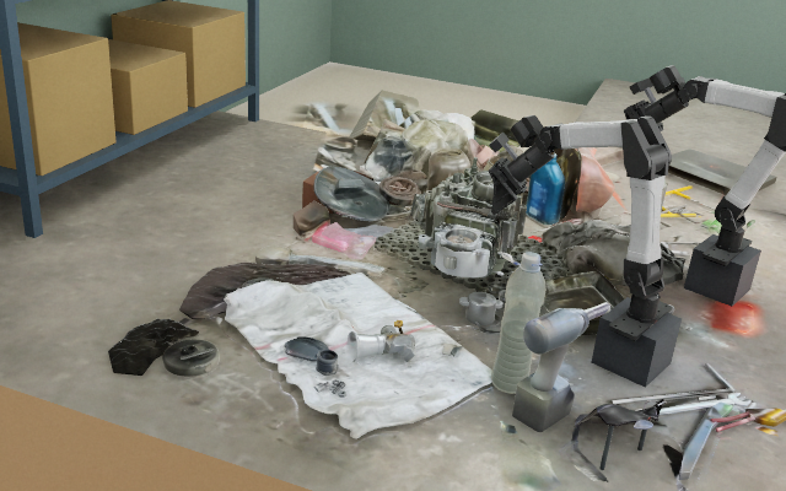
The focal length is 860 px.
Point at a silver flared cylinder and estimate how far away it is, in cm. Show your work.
Position in the image: (376, 347)
Edges: (347, 341), (414, 341)
Size in the image = 414 - 347 = 67 px
Physical size ≈ 15.9 cm
Depth = focal length * physical size / size in the image = 860 * 15.9 / 67 = 204.1 cm
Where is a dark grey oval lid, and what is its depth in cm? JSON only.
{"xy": [311, 349], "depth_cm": 196.5}
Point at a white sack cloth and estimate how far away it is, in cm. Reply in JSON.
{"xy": [426, 373], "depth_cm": 193.7}
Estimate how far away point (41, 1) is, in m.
2.853
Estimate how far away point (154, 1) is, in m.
3.415
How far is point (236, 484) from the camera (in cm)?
43.8
